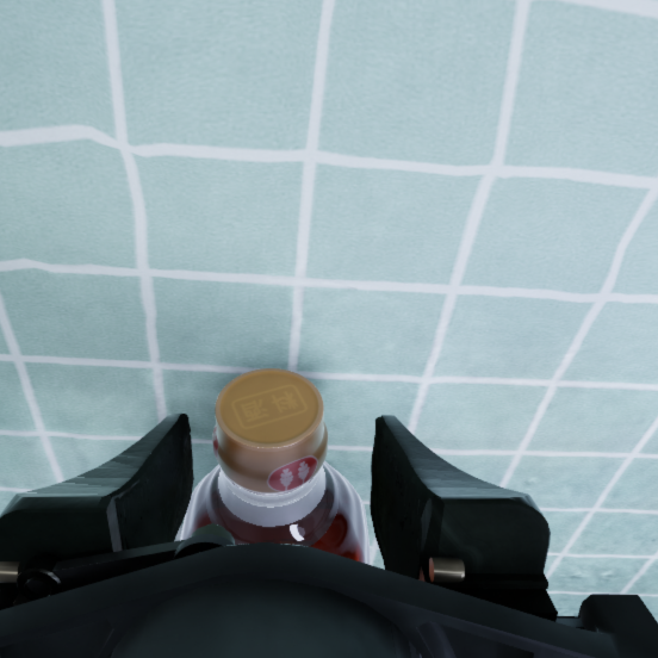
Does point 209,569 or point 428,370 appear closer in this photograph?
point 209,569

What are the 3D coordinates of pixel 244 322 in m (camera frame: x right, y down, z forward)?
(-0.027, -0.002, 0.193)

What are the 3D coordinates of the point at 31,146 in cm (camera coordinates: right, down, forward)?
(-7.6, -4.7, 15.4)

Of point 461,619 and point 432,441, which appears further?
point 432,441

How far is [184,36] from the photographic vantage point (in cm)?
14.0

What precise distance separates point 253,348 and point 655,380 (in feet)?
0.469

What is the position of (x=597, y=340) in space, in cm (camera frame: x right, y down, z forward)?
(8.9, 0.4, 20.5)

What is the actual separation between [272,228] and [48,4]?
73 mm

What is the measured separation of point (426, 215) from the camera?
172 millimetres

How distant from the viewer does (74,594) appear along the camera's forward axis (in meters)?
0.097

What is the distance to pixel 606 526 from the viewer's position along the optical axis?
0.282 m

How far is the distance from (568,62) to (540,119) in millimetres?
13

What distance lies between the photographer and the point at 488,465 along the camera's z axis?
0.246 metres

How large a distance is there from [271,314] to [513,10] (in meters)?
0.101

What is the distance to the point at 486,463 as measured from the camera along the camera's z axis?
0.245 meters

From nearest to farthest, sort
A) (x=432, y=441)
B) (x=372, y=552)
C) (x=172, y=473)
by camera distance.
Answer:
(x=172, y=473), (x=432, y=441), (x=372, y=552)

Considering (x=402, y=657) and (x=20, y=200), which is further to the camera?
(x=20, y=200)

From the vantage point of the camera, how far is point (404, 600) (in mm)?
94

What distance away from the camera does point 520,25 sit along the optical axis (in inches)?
5.60

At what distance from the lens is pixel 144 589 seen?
0.302ft

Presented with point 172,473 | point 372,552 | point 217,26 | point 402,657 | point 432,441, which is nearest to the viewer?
point 402,657

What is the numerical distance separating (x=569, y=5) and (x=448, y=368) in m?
0.110

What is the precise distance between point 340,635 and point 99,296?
136mm
